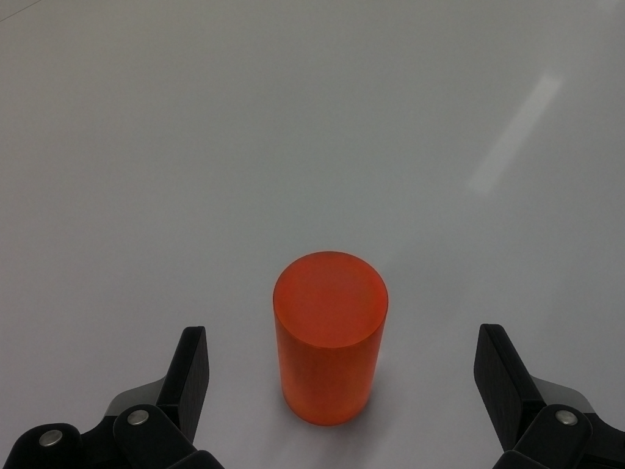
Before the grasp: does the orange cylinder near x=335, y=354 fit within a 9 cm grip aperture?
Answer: Yes.
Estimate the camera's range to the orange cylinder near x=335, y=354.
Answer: 20.1 cm.
